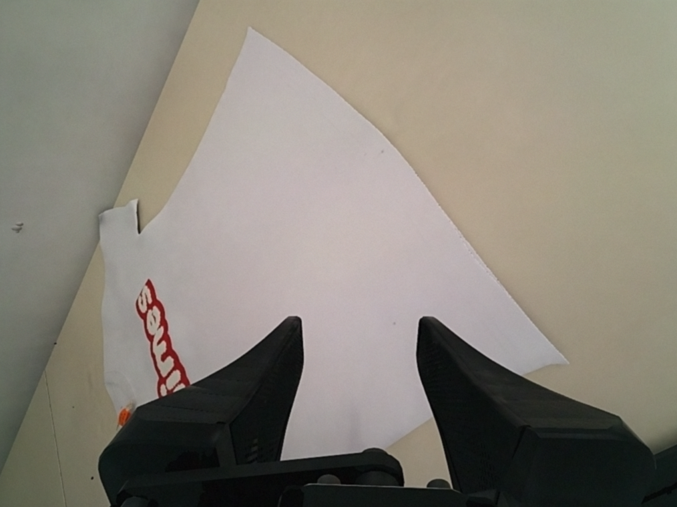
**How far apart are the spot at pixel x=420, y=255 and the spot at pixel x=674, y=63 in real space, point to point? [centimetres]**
17.4

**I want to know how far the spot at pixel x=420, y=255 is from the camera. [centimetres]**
22.1

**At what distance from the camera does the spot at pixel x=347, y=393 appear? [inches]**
9.9

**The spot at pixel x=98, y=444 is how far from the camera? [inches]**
21.7

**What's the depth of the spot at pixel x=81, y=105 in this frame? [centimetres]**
44.1

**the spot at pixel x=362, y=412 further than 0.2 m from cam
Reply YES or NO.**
YES

